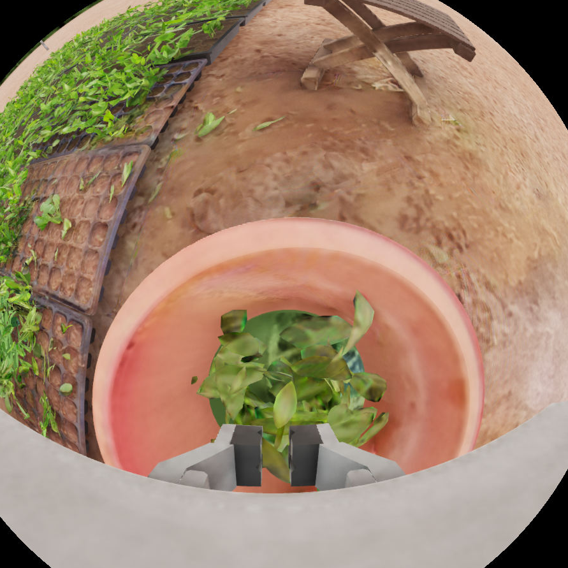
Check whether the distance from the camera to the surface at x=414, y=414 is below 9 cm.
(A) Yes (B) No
B
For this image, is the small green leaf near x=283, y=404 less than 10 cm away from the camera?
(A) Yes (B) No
A
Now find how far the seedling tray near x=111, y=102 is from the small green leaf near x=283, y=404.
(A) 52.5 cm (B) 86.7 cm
A
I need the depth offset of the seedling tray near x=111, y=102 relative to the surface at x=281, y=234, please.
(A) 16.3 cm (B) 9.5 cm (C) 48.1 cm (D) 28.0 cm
A
